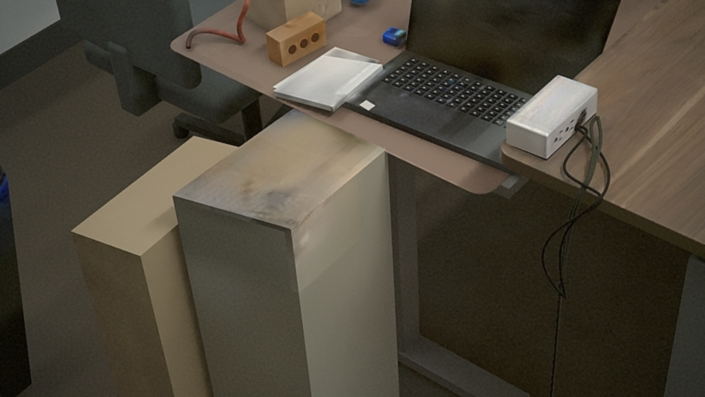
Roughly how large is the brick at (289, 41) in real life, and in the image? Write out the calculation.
Real size ≈ 11.5 cm
Endpoints: (268, 53), (324, 24)
Size in the image = √((324 − 268)² + (53 − 24)²) = 63 px
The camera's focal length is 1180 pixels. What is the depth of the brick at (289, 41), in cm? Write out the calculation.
Depth = focal length × real size ÷ size in the image = 1180 × 11.5 ÷ 63 = 215.4 cm
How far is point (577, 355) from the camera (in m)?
2.585
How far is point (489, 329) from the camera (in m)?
2.659
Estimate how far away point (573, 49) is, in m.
1.933
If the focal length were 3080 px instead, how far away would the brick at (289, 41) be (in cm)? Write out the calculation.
Depth = focal length × real size ÷ size in the image = 3080 × 11.5 ÷ 63 = 562.2 cm
